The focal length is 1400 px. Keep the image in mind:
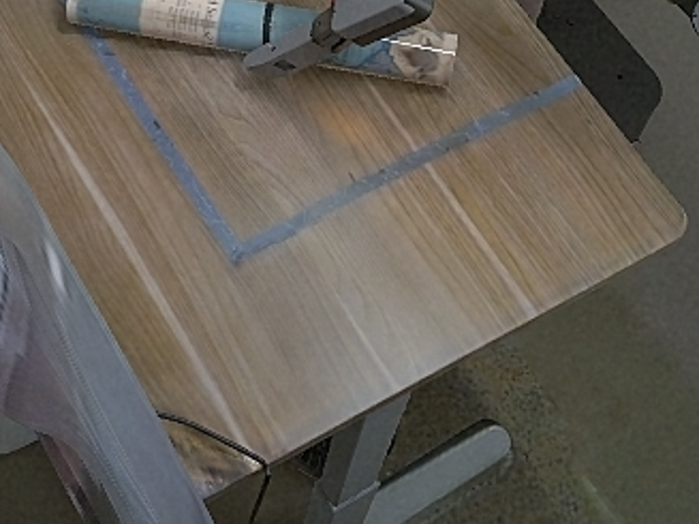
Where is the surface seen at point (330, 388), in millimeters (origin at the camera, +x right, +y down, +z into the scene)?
(-21, 132, 1485)

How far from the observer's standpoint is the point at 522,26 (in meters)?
1.697

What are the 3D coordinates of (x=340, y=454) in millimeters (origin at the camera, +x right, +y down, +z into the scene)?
(-12, 237, 1743)

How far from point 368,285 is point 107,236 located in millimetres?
292

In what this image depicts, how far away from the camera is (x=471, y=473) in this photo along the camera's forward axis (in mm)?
2335

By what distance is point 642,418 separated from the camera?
7.995ft

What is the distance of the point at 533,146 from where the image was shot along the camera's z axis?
1.629 meters

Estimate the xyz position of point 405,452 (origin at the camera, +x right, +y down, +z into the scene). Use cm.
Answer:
(9.0, 31.6, 237.1)

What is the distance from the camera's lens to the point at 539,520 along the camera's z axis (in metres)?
2.346

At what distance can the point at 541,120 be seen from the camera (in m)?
1.644

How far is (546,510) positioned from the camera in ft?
7.724

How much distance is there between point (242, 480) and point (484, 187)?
1.424ft

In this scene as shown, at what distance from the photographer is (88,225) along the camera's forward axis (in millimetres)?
1535

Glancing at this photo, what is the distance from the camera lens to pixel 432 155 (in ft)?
5.291

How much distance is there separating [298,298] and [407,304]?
0.118m
